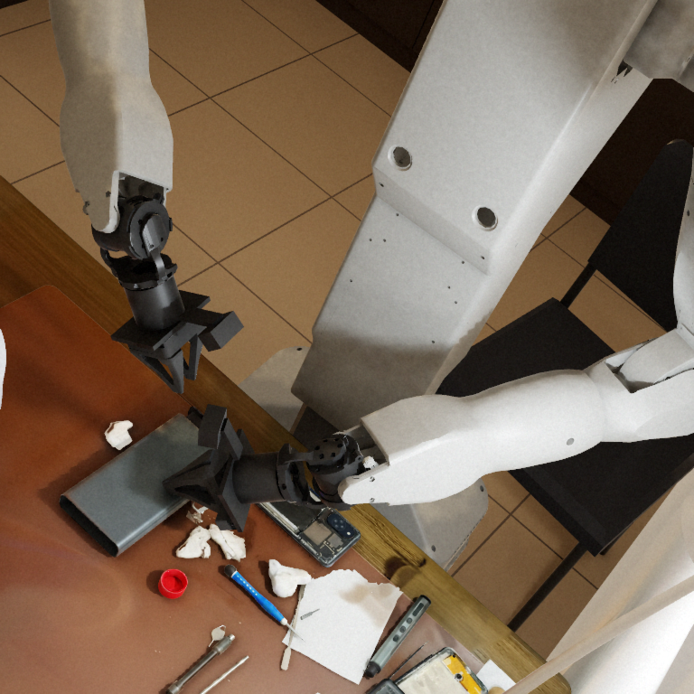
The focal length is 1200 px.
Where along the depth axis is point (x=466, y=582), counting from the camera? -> 248 cm
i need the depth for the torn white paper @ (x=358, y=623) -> 143 cm
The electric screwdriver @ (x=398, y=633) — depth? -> 142 cm
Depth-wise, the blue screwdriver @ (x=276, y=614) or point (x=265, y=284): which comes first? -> the blue screwdriver @ (x=276, y=614)
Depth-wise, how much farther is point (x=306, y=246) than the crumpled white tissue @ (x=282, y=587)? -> 160 cm
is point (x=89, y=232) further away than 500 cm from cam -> no
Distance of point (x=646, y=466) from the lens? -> 221 cm
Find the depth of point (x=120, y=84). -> 129 cm
